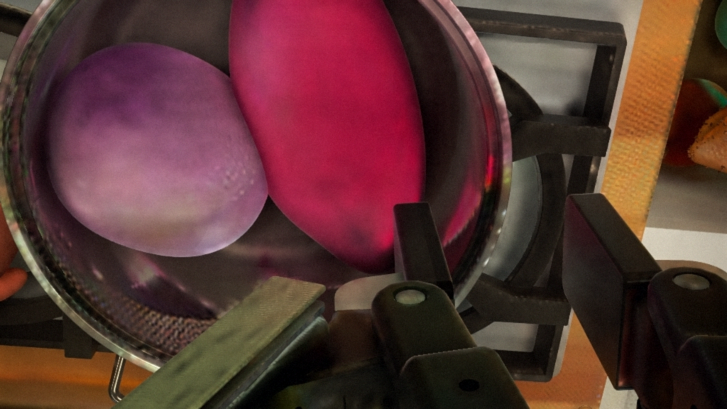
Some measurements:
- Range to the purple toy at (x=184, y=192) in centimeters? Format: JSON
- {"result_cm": 22.1}
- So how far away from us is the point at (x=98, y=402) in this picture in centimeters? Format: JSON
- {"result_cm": 35.5}
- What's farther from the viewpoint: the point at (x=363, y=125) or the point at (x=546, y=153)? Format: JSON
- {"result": "point at (x=546, y=153)"}
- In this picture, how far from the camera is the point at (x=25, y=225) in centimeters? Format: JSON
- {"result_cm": 21.9}
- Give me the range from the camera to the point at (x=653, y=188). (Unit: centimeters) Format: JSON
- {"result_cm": 32.6}
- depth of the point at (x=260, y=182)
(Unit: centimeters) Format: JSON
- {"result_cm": 23.6}
